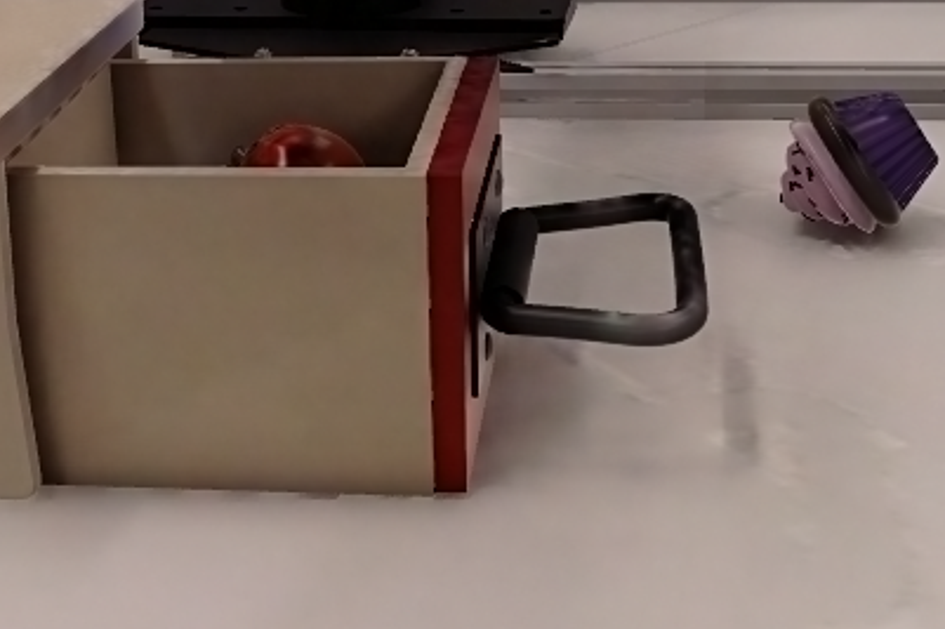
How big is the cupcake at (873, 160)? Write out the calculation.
Physical size ≈ 5.0 cm
Endpoints: (787, 146), (932, 171)
Apparent size = sqrt((932 - 787)^2 + (171 - 146)^2) = 147 px
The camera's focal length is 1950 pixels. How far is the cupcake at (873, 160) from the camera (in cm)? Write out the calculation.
Depth = focal length * physical size / apparent size = 1950 * 5.0 / 147 = 66.3 cm
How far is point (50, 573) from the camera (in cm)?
47.8
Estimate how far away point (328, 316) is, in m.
0.493
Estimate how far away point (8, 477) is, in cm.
51.0
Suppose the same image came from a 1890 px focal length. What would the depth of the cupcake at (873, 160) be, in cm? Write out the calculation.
Depth = focal length * physical size / apparent size = 1890 * 5.0 / 147 = 64.3 cm
